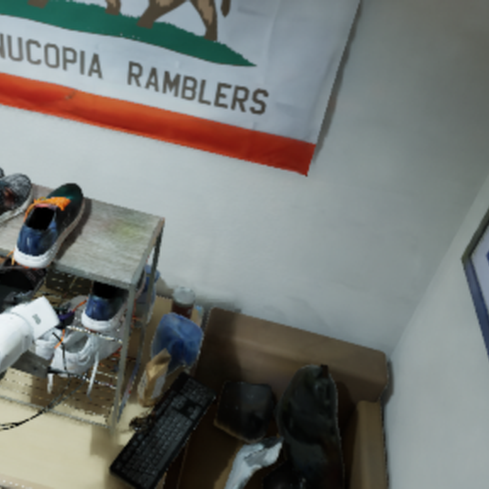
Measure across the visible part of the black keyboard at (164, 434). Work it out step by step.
True size ≈ 16.6 cm
Opposite edges: (137, 416), (183, 446)
Size in the image = √((183 - 137)² + (446 - 416)²) = 55 px
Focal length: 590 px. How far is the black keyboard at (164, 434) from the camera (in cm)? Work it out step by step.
Depth = focal length × true size / size in the image = 590 × 16.6 / 55 = 178.1 cm
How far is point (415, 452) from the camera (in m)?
1.81
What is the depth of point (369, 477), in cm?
190.9
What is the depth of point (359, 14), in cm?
159.3
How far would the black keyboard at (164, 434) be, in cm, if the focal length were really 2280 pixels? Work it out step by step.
Depth = focal length × true size / size in the image = 2280 × 16.6 / 55 = 688.1 cm
